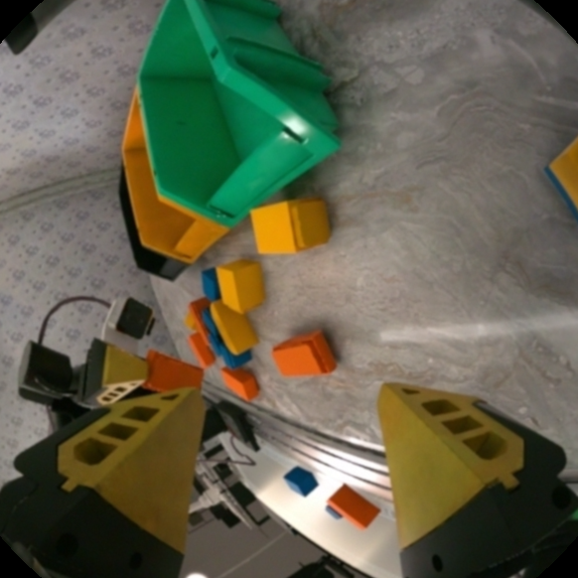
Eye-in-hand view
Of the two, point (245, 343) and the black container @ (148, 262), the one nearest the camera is point (245, 343).
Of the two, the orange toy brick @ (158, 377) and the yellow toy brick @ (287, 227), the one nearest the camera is the yellow toy brick.
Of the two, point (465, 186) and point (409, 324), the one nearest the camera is point (465, 186).
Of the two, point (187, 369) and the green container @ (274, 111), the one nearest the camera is the green container @ (274, 111).
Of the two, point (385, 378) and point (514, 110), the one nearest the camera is point (514, 110).
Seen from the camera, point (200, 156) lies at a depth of 7.3 inches.
